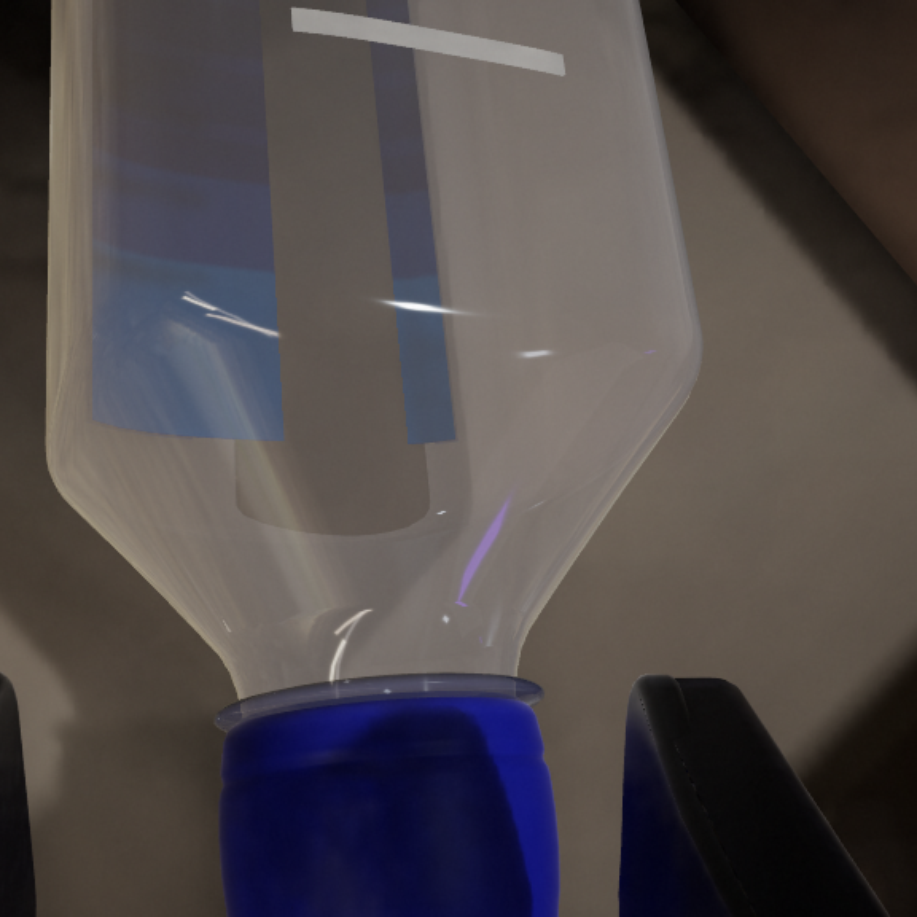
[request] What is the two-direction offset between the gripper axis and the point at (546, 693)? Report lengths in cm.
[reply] Go 2.6 centimetres to the right and 2.0 centimetres down.
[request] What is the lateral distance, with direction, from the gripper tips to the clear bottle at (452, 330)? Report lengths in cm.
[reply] Should be 1.0 centimetres to the right.
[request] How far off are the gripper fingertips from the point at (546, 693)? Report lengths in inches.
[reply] Around 2.8 inches to the point at (546, 693).
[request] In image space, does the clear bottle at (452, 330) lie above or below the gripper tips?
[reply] The clear bottle at (452, 330) appears above the gripper tips in the photo.
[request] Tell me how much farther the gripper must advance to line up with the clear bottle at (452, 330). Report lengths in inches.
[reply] About 0.7 inches, forward only.
